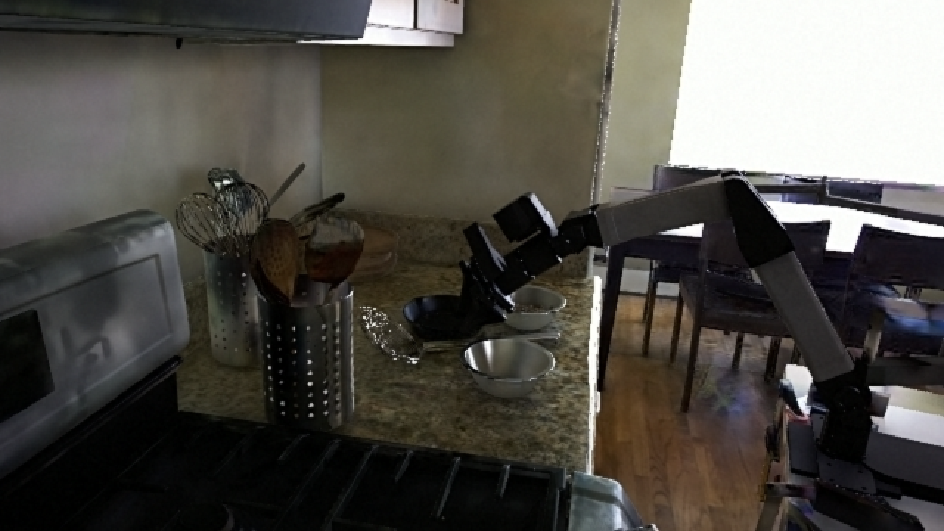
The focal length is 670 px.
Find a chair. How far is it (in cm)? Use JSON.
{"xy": [730, 313], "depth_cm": 259.6}
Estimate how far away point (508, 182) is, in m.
1.474
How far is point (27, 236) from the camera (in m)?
0.762
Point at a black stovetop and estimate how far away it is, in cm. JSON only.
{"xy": [232, 431], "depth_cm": 82.4}
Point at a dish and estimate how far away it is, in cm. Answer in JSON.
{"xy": [519, 368], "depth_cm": 103.6}
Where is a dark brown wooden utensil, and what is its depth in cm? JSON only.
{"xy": [269, 289], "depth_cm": 81.7}
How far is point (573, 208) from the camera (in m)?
1.464
